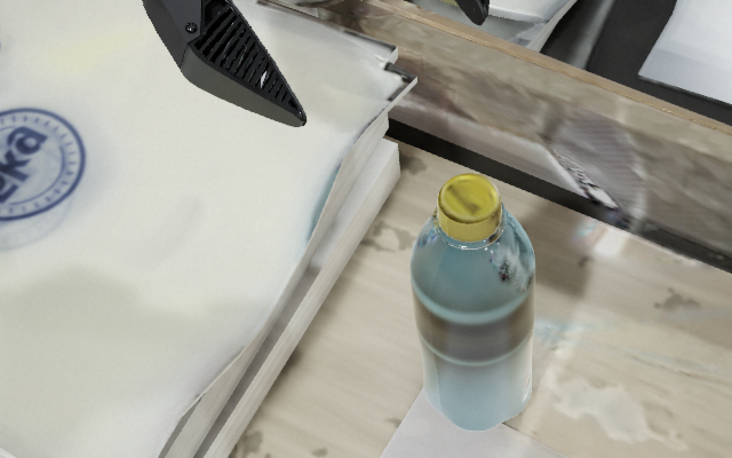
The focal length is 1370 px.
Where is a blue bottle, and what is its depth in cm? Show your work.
Location: (479, 348)
Endpoints: (415, 322), (535, 313)
Size in the image = sqrt((535 - 415)**2 + (322 - 313)**2) = 120 px
Real size ~ 5.7 cm
Depth = focal length * real size / size in the image = 1370 * 5.7 / 120 = 65.1 cm
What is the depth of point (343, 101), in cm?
71.3
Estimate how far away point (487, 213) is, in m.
0.58
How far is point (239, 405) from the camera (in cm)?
72.1
